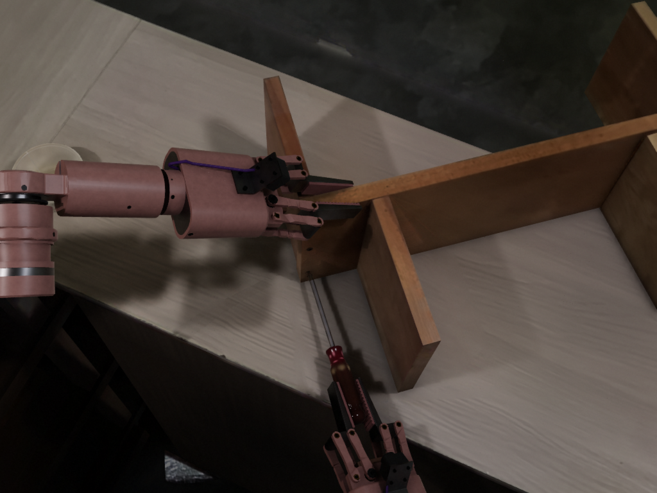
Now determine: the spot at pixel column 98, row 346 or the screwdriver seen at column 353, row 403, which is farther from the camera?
the spot at pixel column 98, row 346
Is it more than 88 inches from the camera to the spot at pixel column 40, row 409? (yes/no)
no
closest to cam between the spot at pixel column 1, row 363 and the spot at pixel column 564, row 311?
the spot at pixel column 564, row 311
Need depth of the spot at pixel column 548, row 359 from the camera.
35.9 inches
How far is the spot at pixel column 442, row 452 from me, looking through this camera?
33.7 inches
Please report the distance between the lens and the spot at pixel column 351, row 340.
35.9 inches
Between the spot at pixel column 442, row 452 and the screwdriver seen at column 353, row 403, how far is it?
4.9 inches
